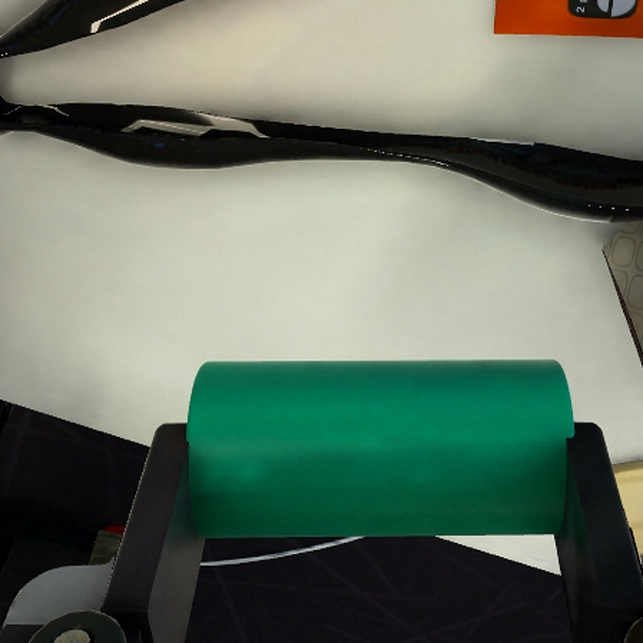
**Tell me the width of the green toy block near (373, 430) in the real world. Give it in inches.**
Roughly 1.1 in.

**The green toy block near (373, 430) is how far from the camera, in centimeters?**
Maybe 14.5 cm.

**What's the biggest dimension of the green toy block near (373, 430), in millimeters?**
Estimated 58 mm.

